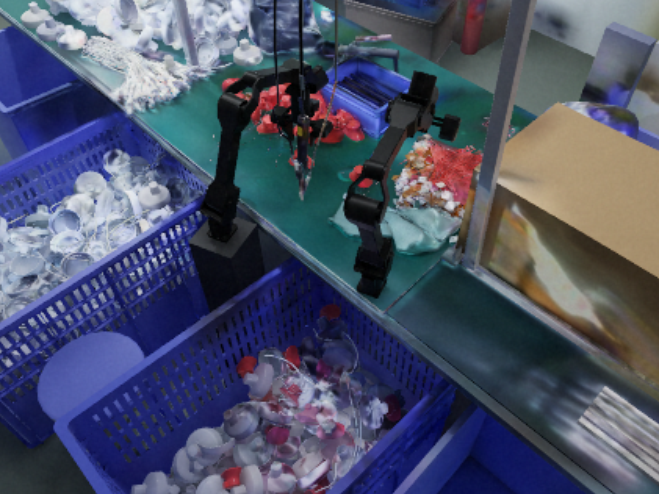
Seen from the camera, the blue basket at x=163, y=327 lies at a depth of 2.23 m.
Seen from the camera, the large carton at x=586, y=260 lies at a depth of 1.30 m.
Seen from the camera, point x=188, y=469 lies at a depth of 1.72 m.
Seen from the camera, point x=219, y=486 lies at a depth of 1.65 m.
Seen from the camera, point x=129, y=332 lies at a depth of 2.10 m.
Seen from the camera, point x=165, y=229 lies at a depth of 1.92 m.
